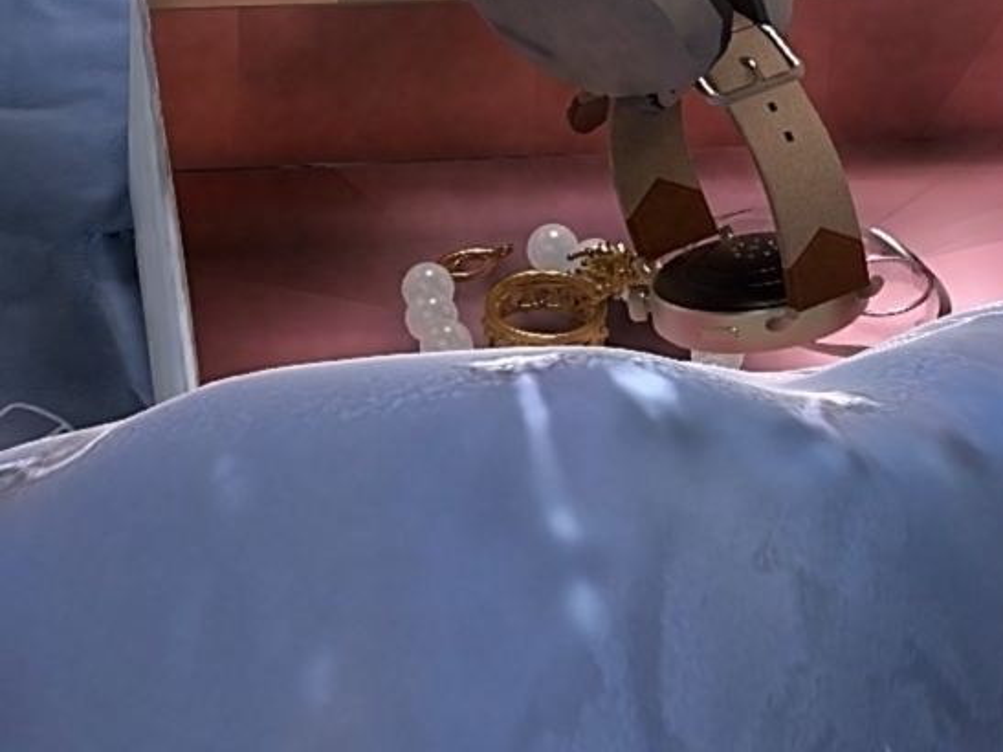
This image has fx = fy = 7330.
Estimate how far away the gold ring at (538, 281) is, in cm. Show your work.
True size ≈ 2.3 cm
Edge pixels: (484, 309), (606, 307)
Apparent size = √((606 - 484)² + (309 - 307)²) = 122 px
Depth = focal length × true size / apparent size = 7330 × 2.3 / 122 = 138.2 cm
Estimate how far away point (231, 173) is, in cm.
144.6
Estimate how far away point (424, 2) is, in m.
1.436
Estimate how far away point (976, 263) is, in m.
1.435
